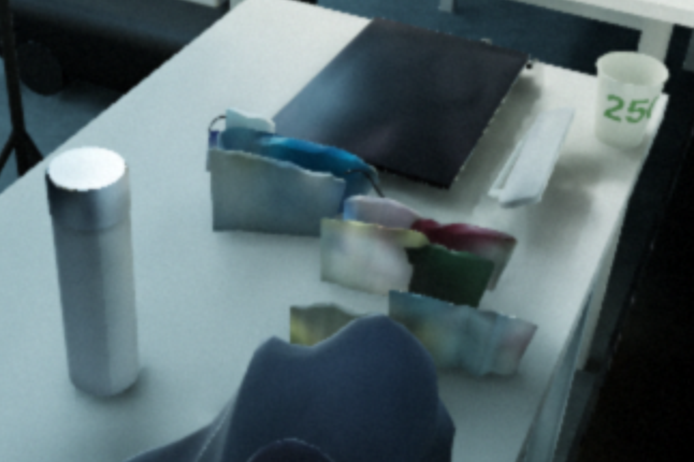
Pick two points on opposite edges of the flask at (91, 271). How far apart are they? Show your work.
True span ≈ 5.9 cm
Edge pixels: (58, 275), (133, 267)
Span in pixels = √((133 − 58)² + (275 − 267)²) = 75 px
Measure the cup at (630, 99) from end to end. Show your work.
True span ≈ 11.4 cm
Edge pixels: (627, 148), (633, 53)
Span in pixels = √((633 − 627)² + (148 − 53)²) = 95 px
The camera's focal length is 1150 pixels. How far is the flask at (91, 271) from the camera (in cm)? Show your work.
Depth = focal length × true span ÷ span in pixels = 1150 × 5.9 ÷ 75 = 90.5 cm
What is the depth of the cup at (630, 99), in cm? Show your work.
Depth = focal length × true span ÷ span in pixels = 1150 × 11.4 ÷ 95 = 138.0 cm
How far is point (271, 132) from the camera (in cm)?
127.2
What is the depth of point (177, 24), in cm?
260.7
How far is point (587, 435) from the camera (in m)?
2.000
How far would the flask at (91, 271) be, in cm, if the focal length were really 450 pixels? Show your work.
Depth = focal length × true span ÷ span in pixels = 450 × 5.9 ÷ 75 = 35.4 cm
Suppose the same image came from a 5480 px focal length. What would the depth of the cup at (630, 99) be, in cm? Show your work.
Depth = focal length × true span ÷ span in pixels = 5480 × 11.4 ÷ 95 = 657.6 cm
